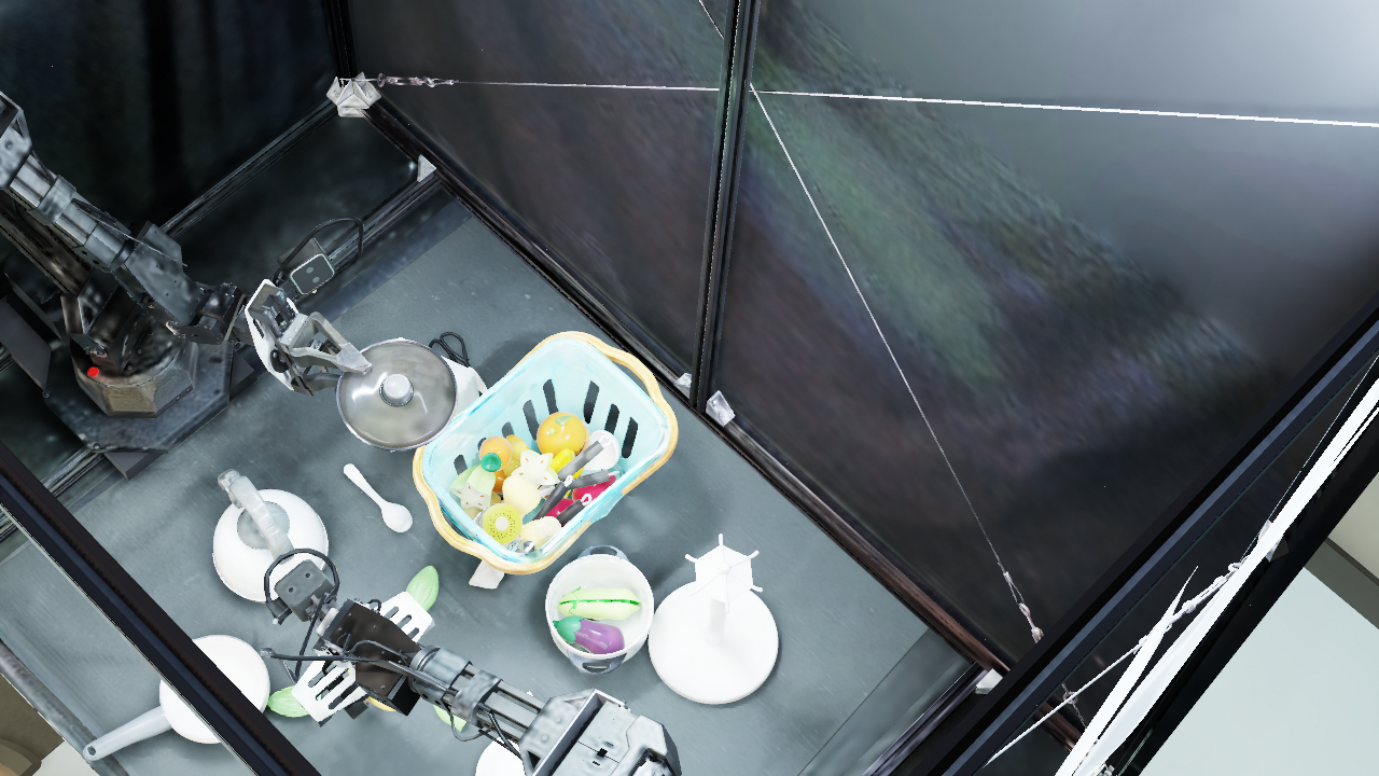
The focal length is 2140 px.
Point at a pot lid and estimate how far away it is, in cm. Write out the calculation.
Pixel: (418, 412)
Endpoints: (336, 395), (457, 395)
Size in pixels = 457 - 336 = 121 px
True size: about 12.1 cm
Distance = focal length * true size / size in pixels = 2140 * 12.1 / 121 = 214.0 cm
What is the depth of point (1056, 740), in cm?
229.0
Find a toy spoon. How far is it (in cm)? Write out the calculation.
Pixel: (397, 518)
Endpoints: (345, 465), (409, 529)
Size in pixels = sqrt((409 - 345)^2 + (529 - 465)^2) = 91 px
True size: about 10.4 cm
Distance = focal length * true size / size in pixels = 2140 * 10.4 / 91 = 244.6 cm
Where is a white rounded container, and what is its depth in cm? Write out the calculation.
Pixel: (308, 528)
Endpoints: (213, 560), (298, 496)
Size in pixels = sqrt((298 - 213)^2 + (560 - 496)^2) = 106 px
True size: about 11.3 cm
Distance = focal length * true size / size in pixels = 2140 * 11.3 / 106 = 228.1 cm
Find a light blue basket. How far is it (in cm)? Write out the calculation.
Pixel: (493, 410)
Endpoints: (445, 539), (646, 366)
Size in pixels = sqrt((646 - 445)^2 + (539 - 366)^2) = 265 px
True size: about 29.3 cm
Distance = focal length * true size / size in pixels = 2140 * 29.3 / 265 = 236.6 cm
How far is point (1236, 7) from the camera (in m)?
1.369
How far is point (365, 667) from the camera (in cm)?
194.6
